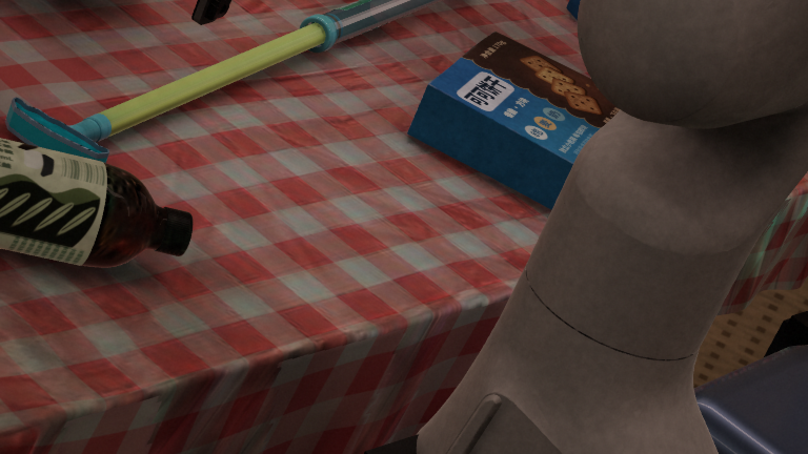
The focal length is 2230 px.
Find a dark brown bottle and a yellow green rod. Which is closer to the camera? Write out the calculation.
Dark brown bottle: at (64, 223), depth: about 133.6 cm
Yellow green rod: at (225, 71), depth: about 165.1 cm
Depths: 133.6 < 165.1
Answer: dark brown bottle
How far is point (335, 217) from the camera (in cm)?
156.8
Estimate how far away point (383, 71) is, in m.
1.820
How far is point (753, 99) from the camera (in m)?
1.119
